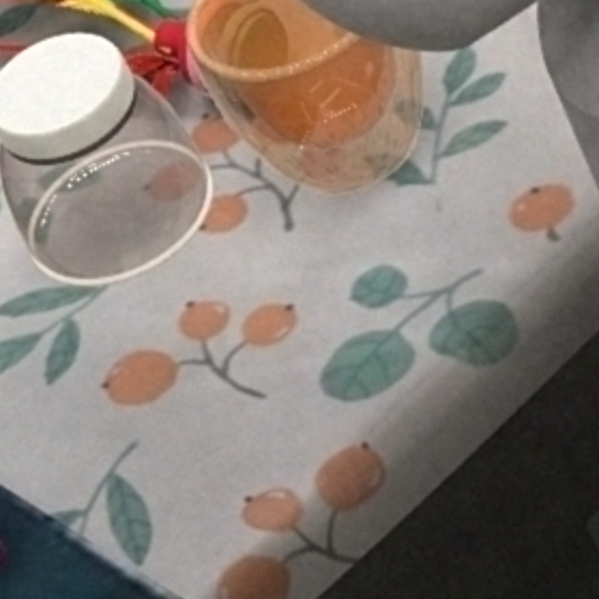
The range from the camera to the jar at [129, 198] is 177 cm.
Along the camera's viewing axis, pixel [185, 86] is 186 cm out.
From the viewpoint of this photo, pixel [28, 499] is 172 cm away.
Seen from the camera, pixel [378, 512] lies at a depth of 169 cm.
